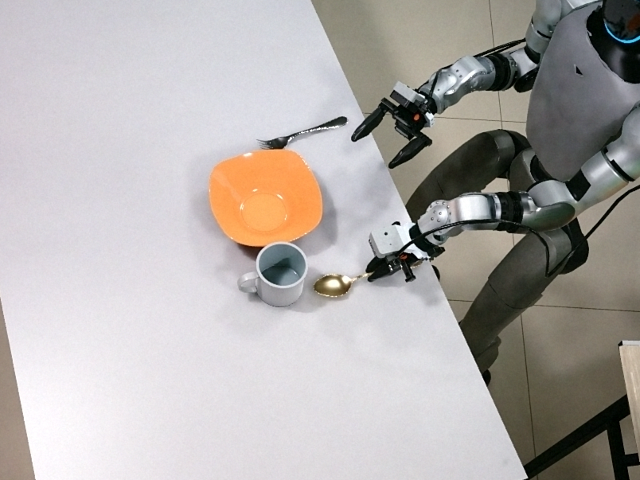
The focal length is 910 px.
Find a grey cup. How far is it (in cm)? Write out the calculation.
Pixel: (271, 276)
Endpoints: (262, 300), (290, 242)
Size in pixels = sqrt((290 - 262)^2 + (300 - 242)^2) = 64 px
True size: about 11.2 cm
Distance from the camera = focal length * true size / size in pixels = 910 * 11.2 / 64 = 159.2 cm
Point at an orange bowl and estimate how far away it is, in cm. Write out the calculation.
Pixel: (243, 193)
Endpoints: (211, 207), (319, 188)
Size in pixels = sqrt((319 - 211)^2 + (207 - 188)^2) = 110 px
True size: about 19.5 cm
Distance from the camera = focal length * true size / size in pixels = 910 * 19.5 / 110 = 161.3 cm
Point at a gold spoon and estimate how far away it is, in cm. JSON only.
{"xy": [324, 287], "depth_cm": 157.3}
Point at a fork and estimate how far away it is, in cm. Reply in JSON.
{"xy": [337, 122], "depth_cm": 175.2}
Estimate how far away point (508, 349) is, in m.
2.345
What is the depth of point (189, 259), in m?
1.609
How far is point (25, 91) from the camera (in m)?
1.776
